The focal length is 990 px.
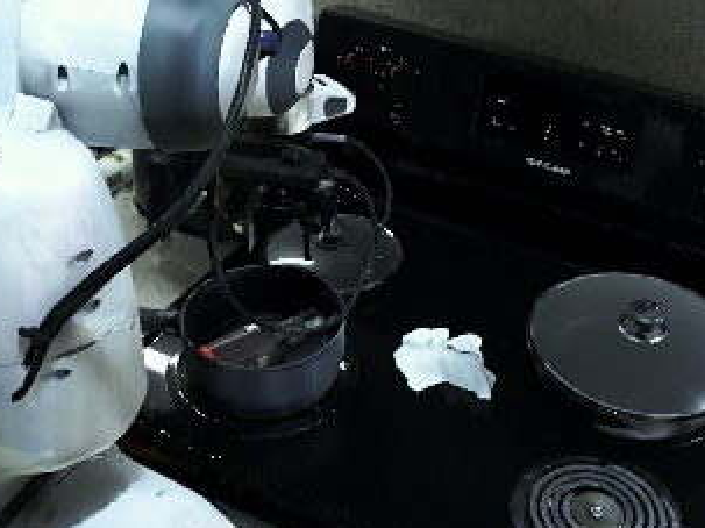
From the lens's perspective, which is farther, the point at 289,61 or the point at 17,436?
the point at 289,61

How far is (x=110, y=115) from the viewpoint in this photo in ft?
1.778

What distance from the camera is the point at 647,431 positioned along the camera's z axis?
1111mm

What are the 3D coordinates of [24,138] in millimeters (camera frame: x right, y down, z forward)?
(-166, -64, 523)

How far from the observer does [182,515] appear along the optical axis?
0.644 metres

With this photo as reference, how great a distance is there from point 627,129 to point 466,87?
0.761 feet

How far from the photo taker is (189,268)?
150.2cm

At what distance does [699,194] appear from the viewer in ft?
4.111

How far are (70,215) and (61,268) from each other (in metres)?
0.028

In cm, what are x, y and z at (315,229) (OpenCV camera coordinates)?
(-4.2, -4.0, 115.0)

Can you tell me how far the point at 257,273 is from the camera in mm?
1267

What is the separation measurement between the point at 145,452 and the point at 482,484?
1.255ft

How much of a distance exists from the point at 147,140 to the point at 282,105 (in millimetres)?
395

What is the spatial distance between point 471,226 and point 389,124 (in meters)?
0.198

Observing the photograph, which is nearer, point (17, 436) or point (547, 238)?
point (17, 436)

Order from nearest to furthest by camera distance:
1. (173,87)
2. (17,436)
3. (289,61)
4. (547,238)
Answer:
(173,87), (17,436), (289,61), (547,238)

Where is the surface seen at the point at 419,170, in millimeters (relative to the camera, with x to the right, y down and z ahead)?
(102, -140, 1480)

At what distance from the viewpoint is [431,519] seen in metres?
1.063

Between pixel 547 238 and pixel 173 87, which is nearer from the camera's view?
pixel 173 87

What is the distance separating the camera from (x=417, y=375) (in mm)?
1239

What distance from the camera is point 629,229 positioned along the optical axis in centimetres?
135.1

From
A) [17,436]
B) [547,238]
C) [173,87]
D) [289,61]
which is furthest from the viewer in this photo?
[547,238]

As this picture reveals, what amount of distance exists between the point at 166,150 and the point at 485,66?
2.799 feet
